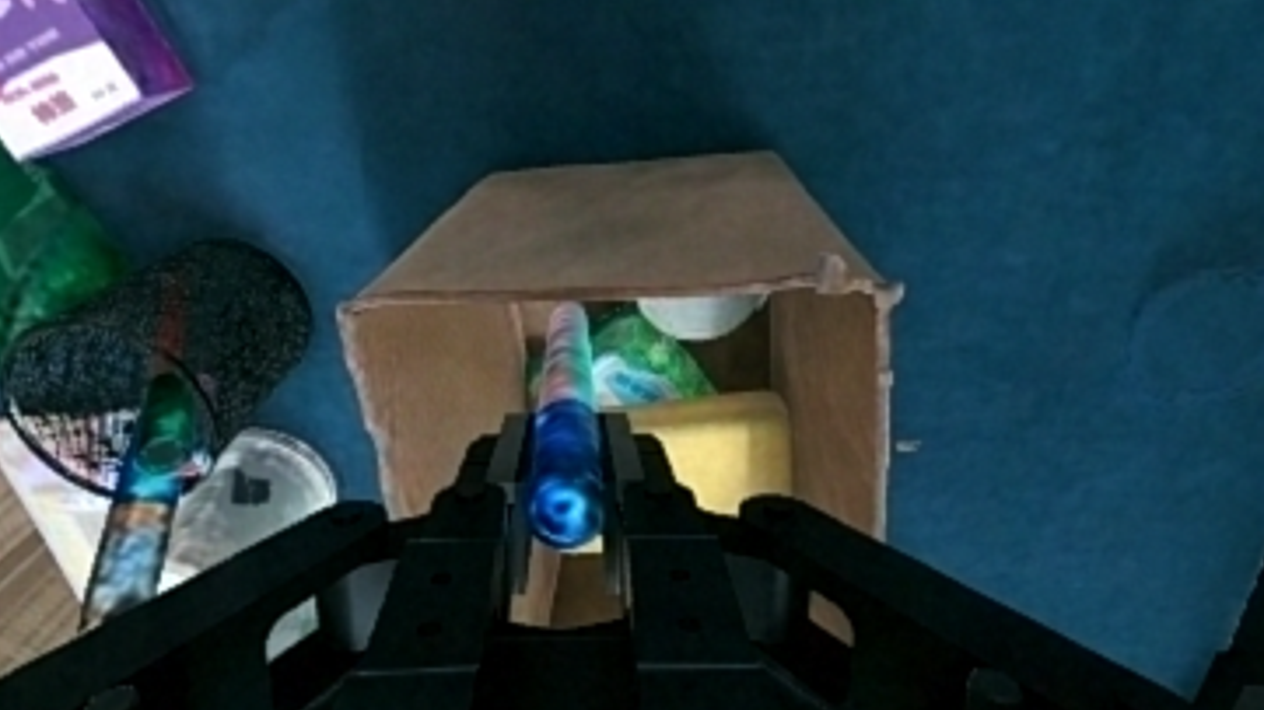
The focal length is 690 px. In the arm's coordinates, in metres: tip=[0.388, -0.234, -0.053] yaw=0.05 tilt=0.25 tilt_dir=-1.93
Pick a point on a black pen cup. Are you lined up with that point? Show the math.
Black pen cup: pixel (264, 323)
Spot straight below the gripper: (575, 416)
Offset right in the picture ≈ -0.153 m
Offset up in the picture ≈ -0.043 m, after correcting for the viewing angle (in raw pixels, the point is above the landing spot)
Picture right, in the arm's axes = (cos(yaw), sin(yaw)) = (cos(0.05), sin(0.05)) = (0.999, 0.050)
Picture up, in the arm's axes = (-sin(yaw), cos(yaw)) = (-0.050, 0.999)
Move = offset right × picture right + offset up × picture up = -0.153 × (0.999, 0.050) + (-0.043) × (-0.050, 0.999) = (-0.151, -0.051) m
New position = tip + move = (0.388, -0.234) + (-0.151, -0.051) = (0.237, -0.285) m
Length of the move = √((-0.151)² + (-0.051)²) = 0.159 m
Lined up (within 0.02 m)? 0.159 ≥ 0.02, so no
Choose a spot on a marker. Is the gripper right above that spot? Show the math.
Marker: pixel (561, 355)
Spot straight below the gripper: (575, 416)
Offset right in the picture ≈ -0.008 m
Offset up in the picture ≈ -0.006 m, after correcting for the viewing angle (in raw pixels, the point is above the landing spot)
Picture right, in the arm's axes = (cos(yaw), sin(yaw)) = (cos(0.05), sin(0.05)) = (0.999, 0.050)
Picture up, in the arm's axes = (-sin(yaw), cos(yaw)) = (-0.050, 0.999)
Move = offset right × picture right + offset up × picture up = -0.008 × (0.999, 0.050) + (-0.006) × (-0.050, 0.999) = (-0.008, -0.006) m
New position = tip + move = (0.388, -0.234) + (-0.008, -0.006) = (0.380, -0.240) m
Length of the move = √((-0.008)² + (-0.006)²) = 0.010 m
Lined up (within 0.02 m)? 0.010 < 0.02, so yes
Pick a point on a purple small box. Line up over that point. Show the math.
Purple small box: pixel (12, 54)
Spot straight below the gripper: (575, 416)
Offset right in the picture ≈ -0.236 m
Offset up in the picture ≈ 0.070 m
Picture right, in the arm's axes = (cos(yaw), sin(yaw)) = (cos(0.05), sin(0.05)) = (0.999, 0.050)
Picture up, in the arm's axes = (-sin(yaw), cos(yaw)) = (-0.050, 0.999)
Move = offset right × picture right + offset up × picture up = -0.236 × (0.999, 0.050) + 0.070 × (-0.050, 0.999) = (-0.239, 0.058) m
New position = tip + move = (0.388, -0.234) + (-0.239, 0.058) = (0.149, -0.176) m
Length of the move = √((-0.239)² + 0.058²) = 0.246 m
Lined up already (within 0.02 m)? 0.246 ≥ 0.02, so no
